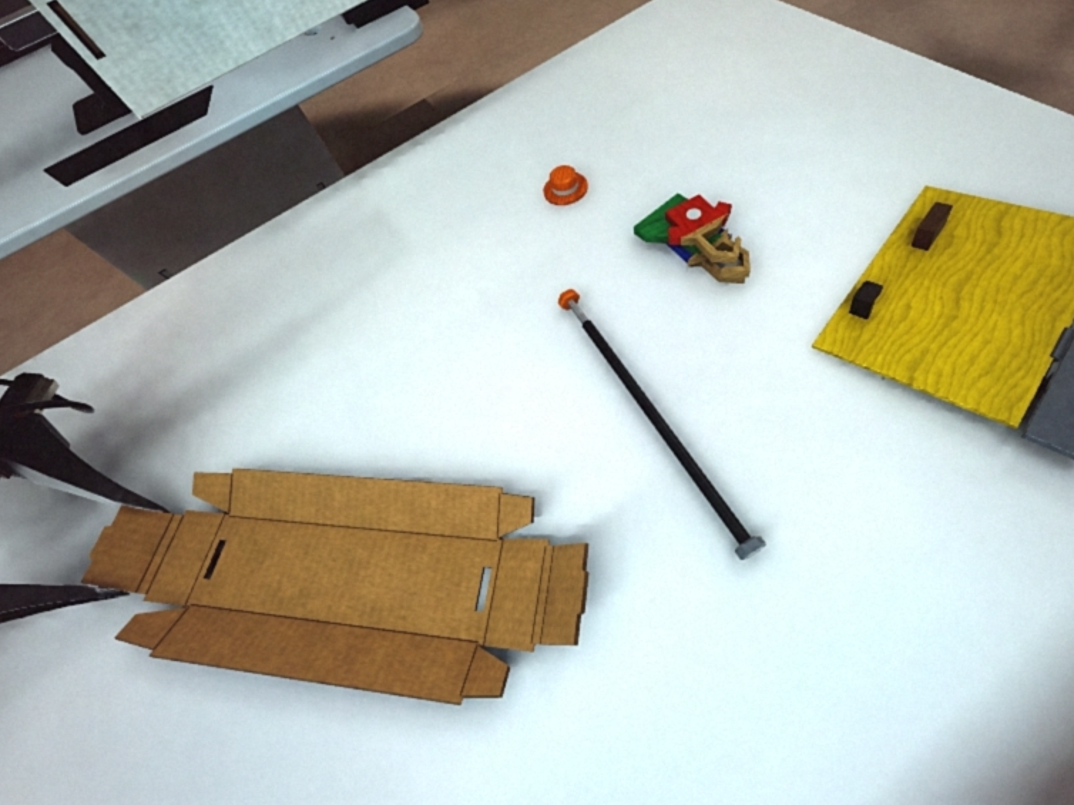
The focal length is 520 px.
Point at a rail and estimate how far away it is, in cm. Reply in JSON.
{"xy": [752, 547], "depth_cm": 25.0}
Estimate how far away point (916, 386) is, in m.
0.281
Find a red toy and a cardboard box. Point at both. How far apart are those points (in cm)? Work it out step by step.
Red toy: pixel (694, 228), depth ~ 34.6 cm
Cardboard box: pixel (312, 549), depth ~ 29.8 cm
Difference across the image ~ 30.3 cm
Depth difference = 34.6 - 29.8 = 4.8 cm
Total distance = sqrt(difference across the image**2 + depth difference**2) = sqrt(30.3**2 + 4.8**2) = 30.7 cm
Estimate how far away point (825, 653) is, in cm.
23.7
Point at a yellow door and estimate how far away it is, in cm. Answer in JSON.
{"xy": [987, 321], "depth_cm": 29.0}
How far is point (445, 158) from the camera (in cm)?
46.5
